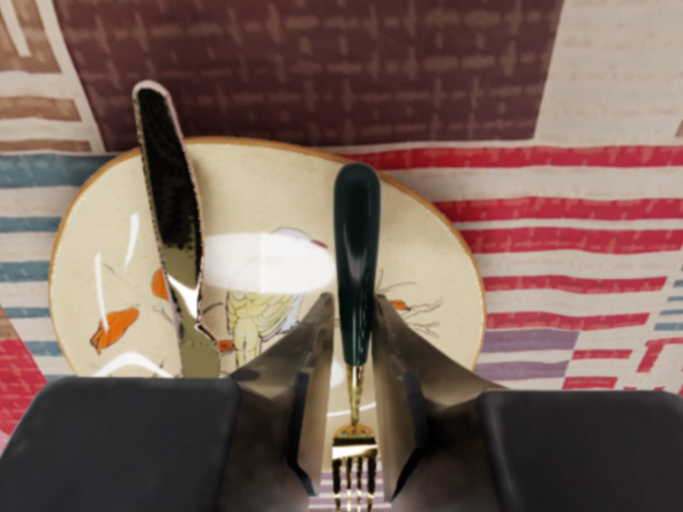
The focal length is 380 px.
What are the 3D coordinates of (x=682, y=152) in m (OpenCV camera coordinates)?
(0.145, -0.044, 0.158)

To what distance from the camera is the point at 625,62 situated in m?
0.142

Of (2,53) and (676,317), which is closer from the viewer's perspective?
(2,53)

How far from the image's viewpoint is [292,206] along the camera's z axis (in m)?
0.159

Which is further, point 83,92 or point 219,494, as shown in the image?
point 83,92

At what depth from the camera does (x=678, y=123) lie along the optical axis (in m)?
0.152

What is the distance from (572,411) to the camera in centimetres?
3.5

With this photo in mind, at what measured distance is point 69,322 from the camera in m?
0.176

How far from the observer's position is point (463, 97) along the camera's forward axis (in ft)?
0.489

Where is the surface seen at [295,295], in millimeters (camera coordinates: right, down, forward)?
(-22, 20, 185)

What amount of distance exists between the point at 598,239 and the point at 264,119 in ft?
0.537

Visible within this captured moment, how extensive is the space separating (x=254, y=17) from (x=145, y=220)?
0.299 ft

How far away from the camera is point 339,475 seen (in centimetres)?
20.0

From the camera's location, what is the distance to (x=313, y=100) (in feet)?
0.497

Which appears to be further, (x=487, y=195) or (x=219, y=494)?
(x=487, y=195)

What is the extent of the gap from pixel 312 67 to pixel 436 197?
0.248 ft

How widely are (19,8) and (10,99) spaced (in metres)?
0.035
